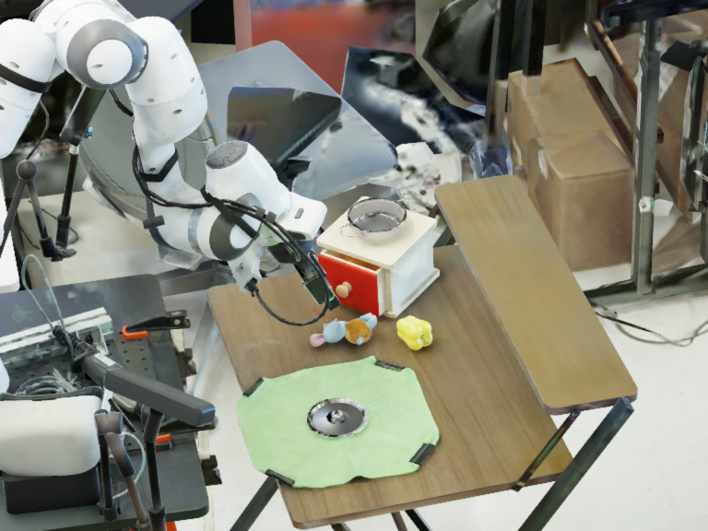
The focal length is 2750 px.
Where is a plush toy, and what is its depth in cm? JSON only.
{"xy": [361, 324], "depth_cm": 449.4}
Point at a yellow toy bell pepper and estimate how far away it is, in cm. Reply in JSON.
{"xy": [411, 327], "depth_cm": 446.6}
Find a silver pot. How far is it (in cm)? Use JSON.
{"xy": [388, 221], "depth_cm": 458.9}
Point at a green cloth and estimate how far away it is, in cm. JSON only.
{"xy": [301, 457], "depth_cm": 426.5}
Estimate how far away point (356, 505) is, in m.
4.18
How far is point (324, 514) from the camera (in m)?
4.16
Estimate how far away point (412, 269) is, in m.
4.58
